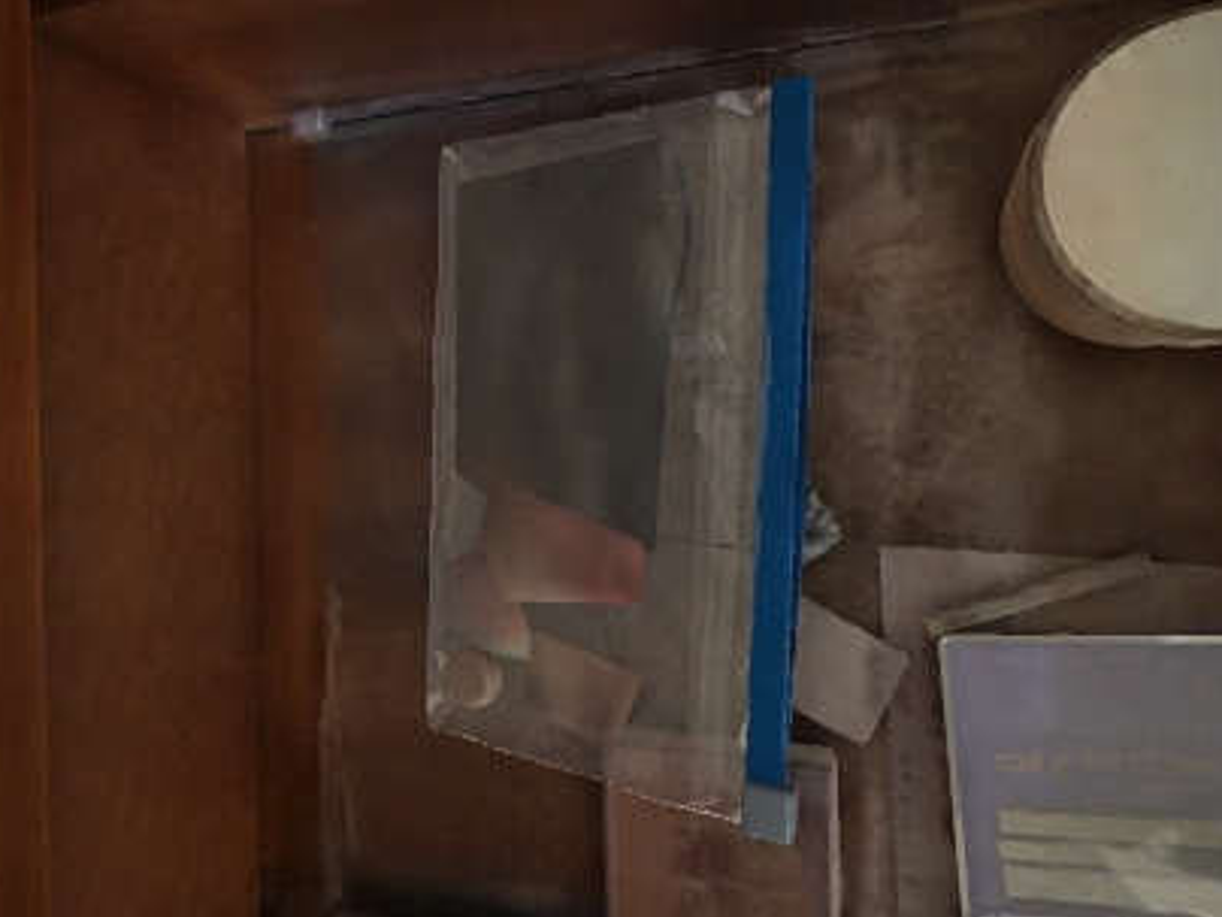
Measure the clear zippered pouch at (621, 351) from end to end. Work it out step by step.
True size ≈ 19.0 cm
Endpoints: (613, 783), (626, 112)
Apparent size = √((626 - 613)² + (783 - 112)²) = 671 px
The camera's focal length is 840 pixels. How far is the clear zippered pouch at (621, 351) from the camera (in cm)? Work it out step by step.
Depth = focal length · true size / apparent size = 840 · 19.0 / 671 = 23.8 cm
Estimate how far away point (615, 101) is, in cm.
26.5
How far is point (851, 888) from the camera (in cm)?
24.7
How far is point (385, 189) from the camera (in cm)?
29.5
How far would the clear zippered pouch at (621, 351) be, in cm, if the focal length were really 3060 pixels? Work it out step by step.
Depth = focal length · true size / apparent size = 3060 · 19.0 / 671 = 86.6 cm
